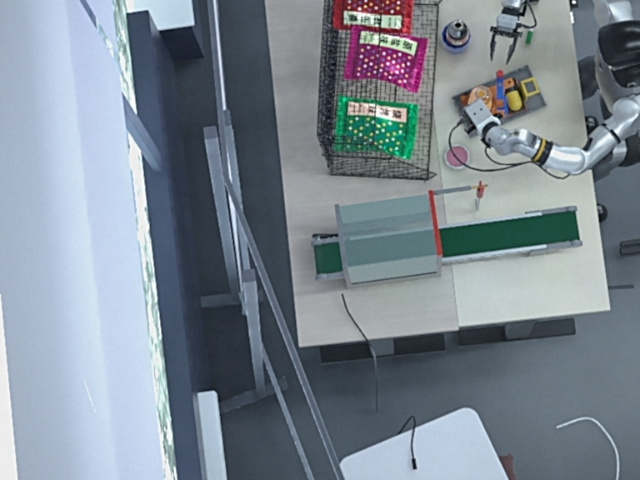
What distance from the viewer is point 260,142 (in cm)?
558.6

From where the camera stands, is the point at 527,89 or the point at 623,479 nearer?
the point at 527,89

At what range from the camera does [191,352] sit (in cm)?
502.0

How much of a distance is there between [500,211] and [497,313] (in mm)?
277

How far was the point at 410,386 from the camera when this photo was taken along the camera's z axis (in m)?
5.41

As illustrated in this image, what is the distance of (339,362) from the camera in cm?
541.7

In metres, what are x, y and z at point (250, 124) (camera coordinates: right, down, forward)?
(-0.222, -0.368, 5.599)

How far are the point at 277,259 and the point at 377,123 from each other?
1.09 metres

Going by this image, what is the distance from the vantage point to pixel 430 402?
5395 mm

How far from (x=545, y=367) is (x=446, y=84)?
1.08m

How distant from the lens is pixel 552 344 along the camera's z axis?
17.742 ft

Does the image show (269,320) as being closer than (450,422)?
No

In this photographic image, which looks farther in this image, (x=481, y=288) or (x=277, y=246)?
(x=277, y=246)

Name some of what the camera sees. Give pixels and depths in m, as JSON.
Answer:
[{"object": "green conveyor", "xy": [542, 236], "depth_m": 4.602}, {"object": "black wire rack", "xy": [327, 117], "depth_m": 4.616}, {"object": "tunnel", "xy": [370, 253], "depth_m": 4.402}]

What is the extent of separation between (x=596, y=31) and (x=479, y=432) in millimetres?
1526

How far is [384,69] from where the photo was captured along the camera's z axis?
4523mm

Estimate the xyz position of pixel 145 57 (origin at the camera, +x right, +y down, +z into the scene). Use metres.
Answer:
(-0.507, -0.529, 5.101)

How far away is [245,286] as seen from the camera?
11.540 feet
